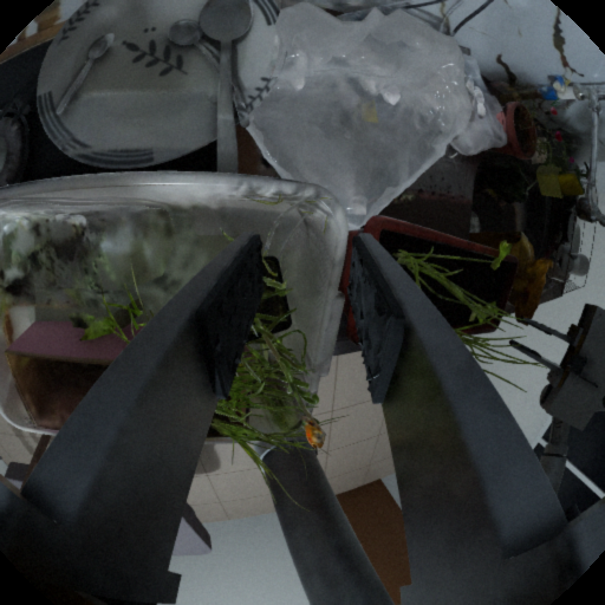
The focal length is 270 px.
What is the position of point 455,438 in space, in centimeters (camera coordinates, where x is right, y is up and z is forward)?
(1.6, -1.4, 2.3)

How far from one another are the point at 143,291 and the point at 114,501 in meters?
0.275

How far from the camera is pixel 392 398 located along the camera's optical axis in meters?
0.046

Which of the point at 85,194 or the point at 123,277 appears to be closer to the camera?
the point at 85,194

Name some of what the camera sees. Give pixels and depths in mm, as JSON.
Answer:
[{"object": "large steel spoon", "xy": [220, 19], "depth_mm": 153}, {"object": "green chive seedling", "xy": [399, 255], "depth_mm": 275}]

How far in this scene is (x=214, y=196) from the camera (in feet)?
0.655

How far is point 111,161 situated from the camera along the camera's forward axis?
6.91 inches

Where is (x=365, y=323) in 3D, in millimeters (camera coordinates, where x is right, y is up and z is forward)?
(15, -5, 63)

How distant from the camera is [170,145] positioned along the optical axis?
0.191 m

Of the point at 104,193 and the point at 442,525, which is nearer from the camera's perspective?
the point at 442,525

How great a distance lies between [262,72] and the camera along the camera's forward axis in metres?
0.187

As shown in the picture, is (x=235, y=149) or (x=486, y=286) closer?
(x=235, y=149)

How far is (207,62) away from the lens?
0.583ft

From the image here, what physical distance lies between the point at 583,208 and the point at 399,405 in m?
0.621

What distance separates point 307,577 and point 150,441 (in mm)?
540

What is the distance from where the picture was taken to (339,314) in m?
0.249

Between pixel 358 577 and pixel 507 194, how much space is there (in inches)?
35.92

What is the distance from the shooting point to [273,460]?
551 mm
